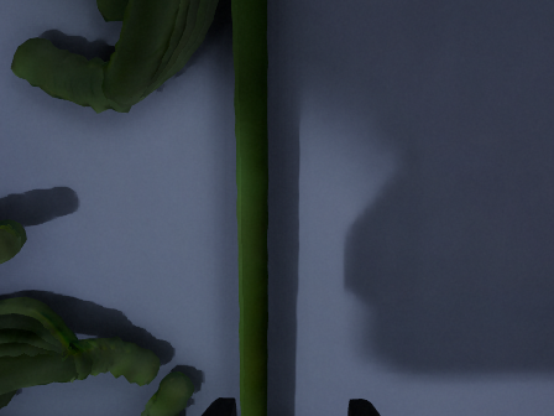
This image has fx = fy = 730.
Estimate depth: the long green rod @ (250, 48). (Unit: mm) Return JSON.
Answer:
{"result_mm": 120}
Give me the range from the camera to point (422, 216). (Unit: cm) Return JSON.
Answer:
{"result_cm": 14.7}
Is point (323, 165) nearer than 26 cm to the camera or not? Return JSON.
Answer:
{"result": true}
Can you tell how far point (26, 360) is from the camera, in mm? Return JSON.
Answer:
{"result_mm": 143}
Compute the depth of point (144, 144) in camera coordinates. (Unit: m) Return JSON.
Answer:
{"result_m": 0.141}
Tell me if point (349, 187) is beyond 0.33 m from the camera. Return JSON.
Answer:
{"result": false}
